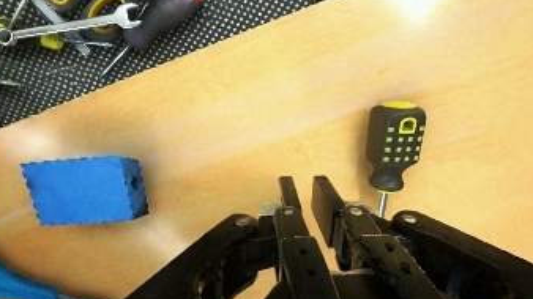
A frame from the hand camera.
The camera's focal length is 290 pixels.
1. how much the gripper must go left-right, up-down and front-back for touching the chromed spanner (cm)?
left: 19.1, then up: 9.6, then forward: 14.4
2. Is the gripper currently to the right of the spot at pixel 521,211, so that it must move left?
No.
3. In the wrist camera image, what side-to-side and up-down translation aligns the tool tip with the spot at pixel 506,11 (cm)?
right: 13.6, then up: 9.9
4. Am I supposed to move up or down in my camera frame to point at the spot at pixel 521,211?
down
